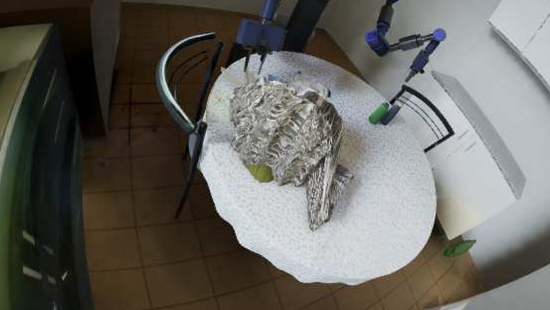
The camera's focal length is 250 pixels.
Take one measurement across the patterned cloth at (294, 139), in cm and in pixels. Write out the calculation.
Real size ≈ 40.8 cm
Edges: (238, 86), (345, 189)
Apparent size = √((345 − 238)² + (189 − 86)²) = 149 px
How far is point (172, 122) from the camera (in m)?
1.569
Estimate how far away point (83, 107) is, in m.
1.068
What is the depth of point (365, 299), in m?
1.203
